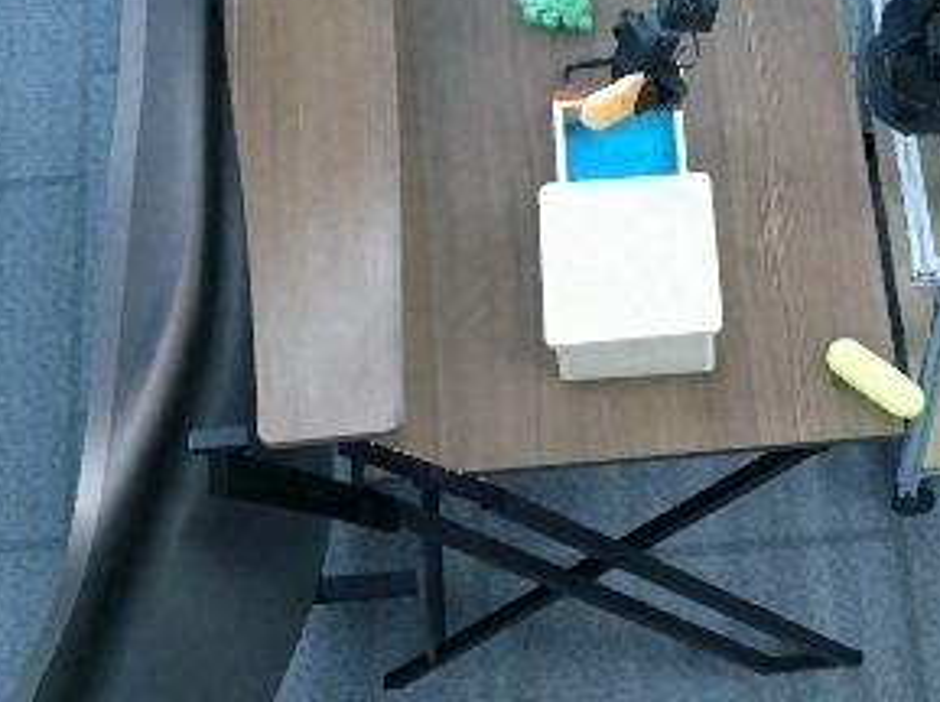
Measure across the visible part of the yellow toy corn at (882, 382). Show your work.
Actual size ≈ 9.3 cm
Edge pixels: (832, 347), (919, 409)
Apparent size = sqrt((919 - 832)^2 + (409 - 347)^2) = 107 px
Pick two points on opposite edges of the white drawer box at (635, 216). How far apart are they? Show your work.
Actual size ≈ 15.0 cm
Edge pixels: (540, 221), (711, 213)
Apparent size = sqrt((711 - 540)^2 + (221 - 213)^2) = 171 px
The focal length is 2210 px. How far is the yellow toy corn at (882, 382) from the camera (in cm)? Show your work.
Distance = focal length * actual size / apparent size = 2210 * 9.3 / 107 = 192.1 cm
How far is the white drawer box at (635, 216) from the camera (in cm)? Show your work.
Distance = focal length * actual size / apparent size = 2210 * 15.0 / 171 = 193.9 cm
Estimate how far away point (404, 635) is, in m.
2.617
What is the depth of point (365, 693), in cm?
258.7
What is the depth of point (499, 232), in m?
2.049
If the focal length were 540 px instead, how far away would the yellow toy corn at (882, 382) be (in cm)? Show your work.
Distance = focal length * actual size / apparent size = 540 * 9.3 / 107 = 46.9 cm
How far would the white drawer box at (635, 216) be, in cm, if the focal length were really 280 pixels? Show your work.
Distance = focal length * actual size / apparent size = 280 * 15.0 / 171 = 24.6 cm
